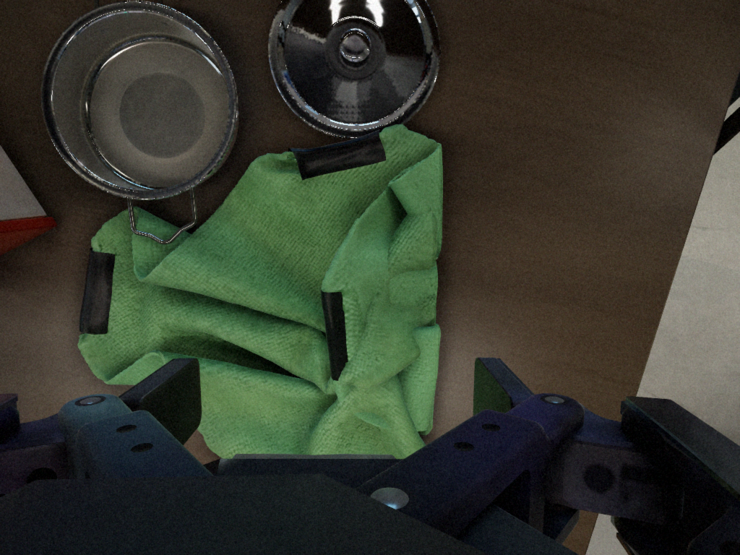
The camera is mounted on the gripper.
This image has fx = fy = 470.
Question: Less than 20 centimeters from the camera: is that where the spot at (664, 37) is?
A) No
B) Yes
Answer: A

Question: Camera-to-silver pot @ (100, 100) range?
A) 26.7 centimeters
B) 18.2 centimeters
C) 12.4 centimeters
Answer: A

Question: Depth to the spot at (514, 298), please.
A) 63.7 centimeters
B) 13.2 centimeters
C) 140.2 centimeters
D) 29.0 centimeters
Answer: D

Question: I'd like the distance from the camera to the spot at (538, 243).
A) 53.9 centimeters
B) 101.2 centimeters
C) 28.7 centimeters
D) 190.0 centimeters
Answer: C

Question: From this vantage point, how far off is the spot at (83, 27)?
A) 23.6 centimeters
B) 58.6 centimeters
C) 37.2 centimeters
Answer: A

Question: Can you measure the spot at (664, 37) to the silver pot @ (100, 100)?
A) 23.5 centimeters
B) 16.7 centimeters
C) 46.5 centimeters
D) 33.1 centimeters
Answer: D

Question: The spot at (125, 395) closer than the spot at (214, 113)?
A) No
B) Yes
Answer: B

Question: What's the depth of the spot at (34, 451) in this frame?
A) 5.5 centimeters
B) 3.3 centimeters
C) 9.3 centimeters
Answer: C

